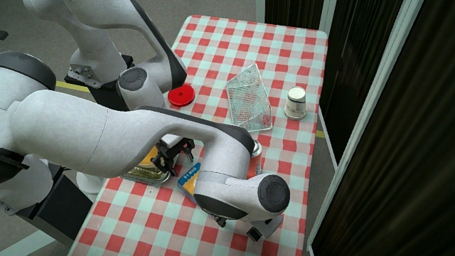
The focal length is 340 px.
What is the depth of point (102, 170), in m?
0.51
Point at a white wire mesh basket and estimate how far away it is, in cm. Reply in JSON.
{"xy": [233, 82], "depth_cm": 115.4}
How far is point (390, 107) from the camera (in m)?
0.62
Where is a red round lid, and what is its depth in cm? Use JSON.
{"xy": [188, 92], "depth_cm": 119.3}
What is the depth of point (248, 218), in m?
0.71
